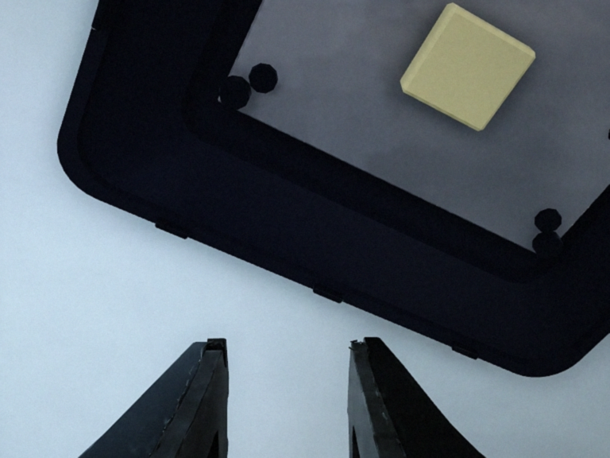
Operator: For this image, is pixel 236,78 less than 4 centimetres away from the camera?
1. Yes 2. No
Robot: 2
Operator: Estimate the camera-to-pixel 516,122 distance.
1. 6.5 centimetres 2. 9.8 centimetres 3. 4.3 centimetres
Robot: 2
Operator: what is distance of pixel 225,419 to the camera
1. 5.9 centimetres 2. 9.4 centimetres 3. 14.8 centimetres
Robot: 2
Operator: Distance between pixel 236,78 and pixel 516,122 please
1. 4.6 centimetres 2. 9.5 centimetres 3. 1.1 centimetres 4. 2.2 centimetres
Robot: 1
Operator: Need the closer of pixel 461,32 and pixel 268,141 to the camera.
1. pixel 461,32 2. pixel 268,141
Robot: 1
